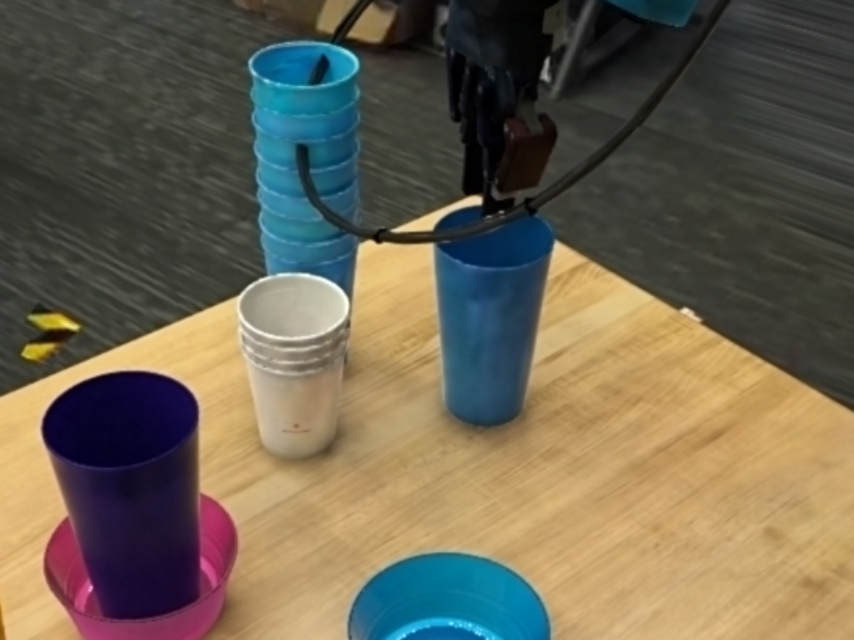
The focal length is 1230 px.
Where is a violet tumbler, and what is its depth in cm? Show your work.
Location: (127, 548)
Opposite edges: (62, 496), (200, 494)
Size in pixels = √((200 − 62)² + (496 − 494)²) = 138 px
Real size ≈ 7.9 cm
Depth = focal length × real size / size in pixels = 1230 × 7.9 / 138 = 70.4 cm
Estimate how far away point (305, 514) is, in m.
0.865
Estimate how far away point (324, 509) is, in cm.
87.0
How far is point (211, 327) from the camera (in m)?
1.037
